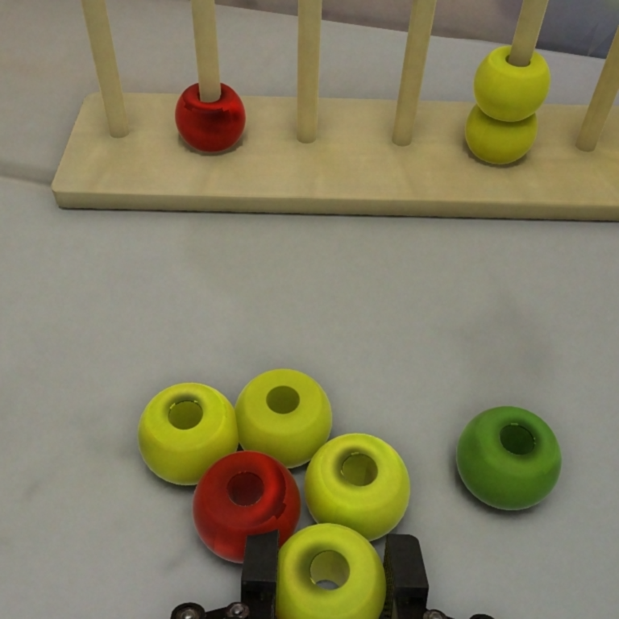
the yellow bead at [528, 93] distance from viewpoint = 25 cm
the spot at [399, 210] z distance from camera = 27 cm
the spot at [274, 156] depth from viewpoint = 28 cm
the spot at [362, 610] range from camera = 16 cm
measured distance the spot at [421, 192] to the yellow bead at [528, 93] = 5 cm
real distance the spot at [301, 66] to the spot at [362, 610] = 19 cm
